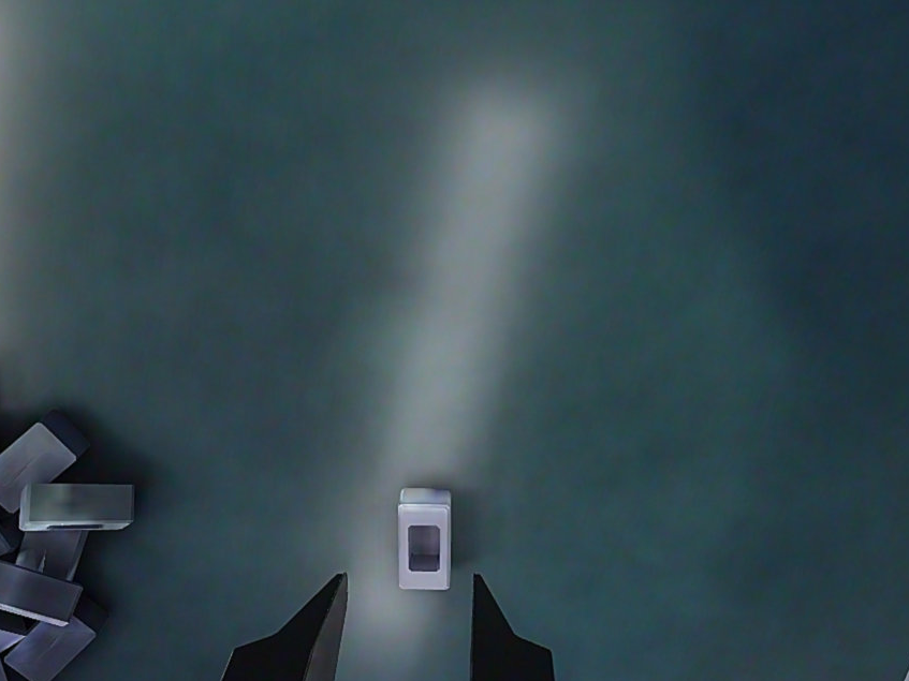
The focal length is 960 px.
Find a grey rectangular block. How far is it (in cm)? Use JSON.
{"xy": [33, 596], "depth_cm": 18.7}
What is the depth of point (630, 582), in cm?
20.8
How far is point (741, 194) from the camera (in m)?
0.18
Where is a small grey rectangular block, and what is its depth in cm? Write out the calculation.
Location: (418, 512)
Edges: (424, 488), (424, 588)
Span in pixels = 588 - 488 = 100 px
Real span: about 2.1 cm
Distance from the camera = focal length * real span / span in pixels = 960 * 2.1 / 100 = 20.2 cm
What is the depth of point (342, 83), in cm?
17.6
